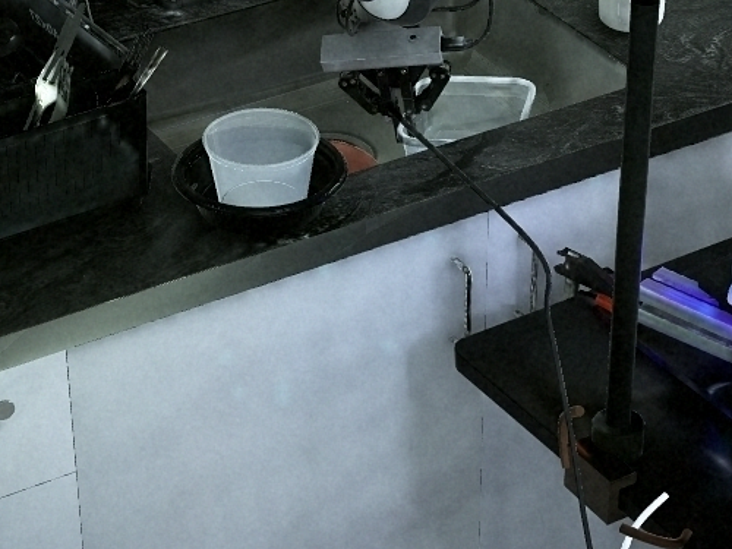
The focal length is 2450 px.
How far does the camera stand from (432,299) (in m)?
2.607

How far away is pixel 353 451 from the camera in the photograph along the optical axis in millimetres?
2653

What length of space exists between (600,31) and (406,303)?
1.486 ft

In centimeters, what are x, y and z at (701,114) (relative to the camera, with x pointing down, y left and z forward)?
(-17.4, -36.6, 267.5)

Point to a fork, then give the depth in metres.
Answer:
(62,101), 2.335 metres

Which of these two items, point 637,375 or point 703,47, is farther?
point 703,47

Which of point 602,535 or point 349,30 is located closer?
point 349,30

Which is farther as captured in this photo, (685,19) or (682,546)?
(685,19)

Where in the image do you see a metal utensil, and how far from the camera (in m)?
(155, 57), 2.369 m

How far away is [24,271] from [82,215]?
0.373 ft

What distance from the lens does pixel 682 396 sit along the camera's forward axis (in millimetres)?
2434

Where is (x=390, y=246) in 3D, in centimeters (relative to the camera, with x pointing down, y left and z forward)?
(-2.9, -2.5, 253.9)

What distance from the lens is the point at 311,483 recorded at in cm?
264.2

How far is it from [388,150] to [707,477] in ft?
2.402

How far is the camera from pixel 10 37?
260.6 centimetres

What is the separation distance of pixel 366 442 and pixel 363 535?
0.126 meters

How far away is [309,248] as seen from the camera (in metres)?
2.465

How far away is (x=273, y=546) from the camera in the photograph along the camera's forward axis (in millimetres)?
2657

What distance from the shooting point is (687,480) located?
7.608 feet
